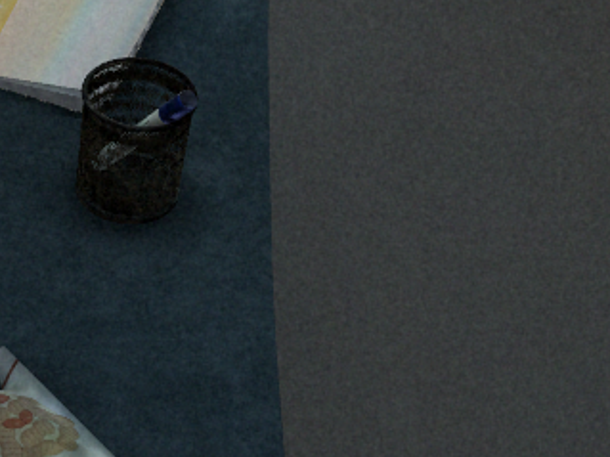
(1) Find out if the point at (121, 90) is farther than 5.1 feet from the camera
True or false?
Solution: true
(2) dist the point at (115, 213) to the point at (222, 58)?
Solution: approx. 0.7 feet
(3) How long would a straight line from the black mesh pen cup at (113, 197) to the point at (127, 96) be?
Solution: approx. 0.5 feet
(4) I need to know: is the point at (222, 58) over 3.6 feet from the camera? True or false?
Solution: true
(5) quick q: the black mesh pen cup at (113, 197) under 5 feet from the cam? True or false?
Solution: false
